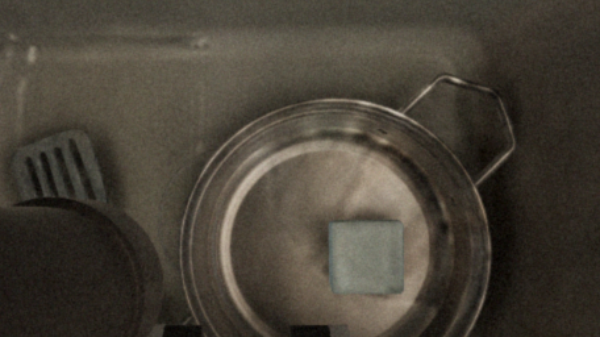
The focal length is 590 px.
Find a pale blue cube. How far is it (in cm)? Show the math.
Location: (379, 256)
Edge pixels: (328, 256), (403, 256)
Apparent size = 403 - 328 = 75 px
True size ≈ 2.4 cm
Distance = focal length · true size / apparent size = 590 · 2.4 / 75 = 18.9 cm
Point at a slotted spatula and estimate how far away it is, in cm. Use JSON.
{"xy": [90, 162], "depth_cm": 22.3}
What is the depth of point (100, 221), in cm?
7.9
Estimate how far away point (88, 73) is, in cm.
23.0
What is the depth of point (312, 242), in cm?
22.1
